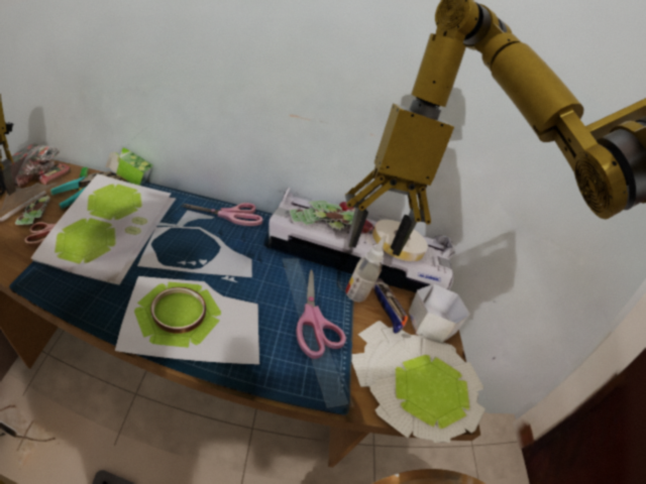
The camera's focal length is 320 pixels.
**Question:** 40 inches — is the white paper offcut at (220, 267) closer than that to the camera? Answer in JSON.
**Answer:** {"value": true}

**Question:** What's the depth to the dotted template at (395, 416), in inches? Answer in JSON.
**Answer:** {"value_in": 15.2}

**Question:** Quick check: how far is pixel (485, 393) from the blue cutting mat at (68, 304), in inches? Answer in JSON.
**Answer:** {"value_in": 54.8}

**Question:** What's the distance from my viewpoint to the green hexagon paper sheet at (233, 341), in inches? Answer in JSON.
**Answer:** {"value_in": 17.0}

**Question:** Find which of the blue cutting mat at (68, 304) and pixel (454, 268) lies farther from the camera. Answer in JSON.
**Answer:** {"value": "pixel (454, 268)"}

**Question:** Please report the distance between the lens and the glue bottle at (367, 278). [inches] Answer in JSON.
**Answer:** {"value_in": 20.8}

